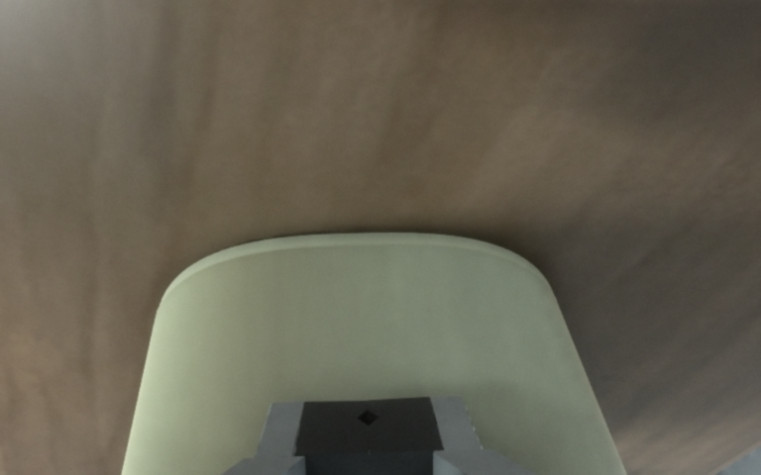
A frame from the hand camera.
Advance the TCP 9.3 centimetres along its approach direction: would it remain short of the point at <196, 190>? No
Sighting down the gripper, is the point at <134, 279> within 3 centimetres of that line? No
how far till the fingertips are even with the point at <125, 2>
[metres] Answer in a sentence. Only counting the approach direction, the point at <125, 2> is forward of the fingertip plane by 0.045 metres.
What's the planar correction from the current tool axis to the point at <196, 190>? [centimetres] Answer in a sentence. The in-plane displacement from the gripper axis to the point at <196, 190> amounts to 4.4 centimetres left and 3.1 centimetres up.
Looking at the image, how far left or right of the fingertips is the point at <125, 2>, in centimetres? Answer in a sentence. The lateral move that lines the hand up with the point at <125, 2> is 4.9 centimetres left.
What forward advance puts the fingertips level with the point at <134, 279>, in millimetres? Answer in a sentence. Depth-wise, along the approach, the point at <134, 279> lies in front of the fingers by 87 millimetres.
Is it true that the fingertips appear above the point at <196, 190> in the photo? No.
